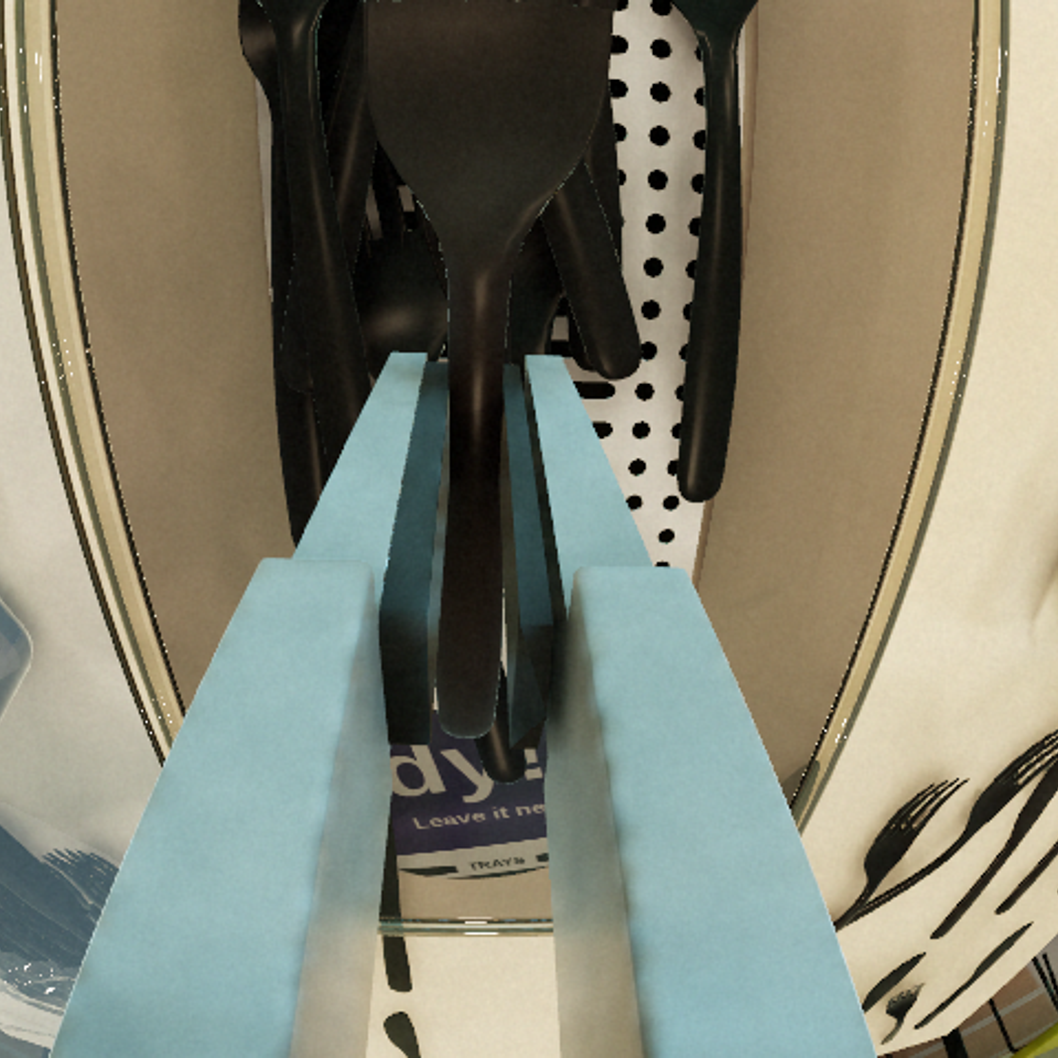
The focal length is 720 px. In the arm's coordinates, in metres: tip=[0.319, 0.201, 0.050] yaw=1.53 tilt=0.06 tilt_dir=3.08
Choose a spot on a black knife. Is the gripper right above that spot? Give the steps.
Black knife: at (1052, 779)
Where the gripper would land: (475, 340)
Offset right in the image ~ 0.243 m
Offset up in the image ~ -0.161 m
Image right, in the arm's axes = (cos(yaw), sin(yaw)) = (cos(1.53), sin(1.53)) = (0.041, 0.999)
Image up, in the arm's axes = (-sin(yaw), cos(yaw)) = (-0.999, 0.041)
Move = offset right * image right + offset up * image up = 0.243 * (0.041, 0.999) + (-0.161) * (-0.999, 0.041) = (0.171, 0.236) m
New position = tip + move = (0.319, 0.201) + (0.171, 0.236) = (0.490, 0.437) m
Length of the move = sqrt(0.171**2 + 0.236**2) = 0.291 m
Lined up (within 0.02 m)? 0.291 >= 0.02, so no
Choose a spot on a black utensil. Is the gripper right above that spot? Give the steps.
Black utensil: at (699, 402)
Where the gripper would land: (475, 340)
Offset right in the image ~ 0.043 m
Offset up in the image ~ -0.013 m
Image right, in the arm's axes = (cos(yaw), sin(yaw)) = (cos(1.53), sin(1.53)) = (0.041, 0.999)
Image up, in the arm's axes = (-sin(yaw), cos(yaw)) = (-0.999, 0.041)
Move = offset right * image right + offset up * image up = 0.043 * (0.041, 0.999) + (-0.013) * (-0.999, 0.041) = (0.015, 0.042) m
New position = tip + move = (0.319, 0.201) + (0.015, 0.042) = (0.334, 0.243) m
Length of the move = sqrt(0.015**2 + 0.042**2) = 0.045 m
Lined up (within 0.02 m)? 0.045 >= 0.02, so no
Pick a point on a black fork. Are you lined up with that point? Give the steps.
Black fork: at (981, 807)
Where the gripper would land: (475, 340)
Offset right in the image ~ 0.204 m
Offset up in the image ~ -0.169 m
Image right, in the arm's axes = (cos(yaw), sin(yaw)) = (cos(1.53), sin(1.53)) = (0.041, 0.999)
Image up, in the arm's axes = (-sin(yaw), cos(yaw)) = (-0.999, 0.041)
Move = offset right * image right + offset up * image up = 0.204 * (0.041, 0.999) + (-0.169) * (-0.999, 0.041) = (0.177, 0.197) m
New position = tip + move = (0.319, 0.201) + (0.177, 0.197) = (0.496, 0.398) m
Length of the move = sqrt(0.177**2 + 0.197**2) = 0.265 m
Lined up (within 0.02 m)? 0.265 >= 0.02, so no
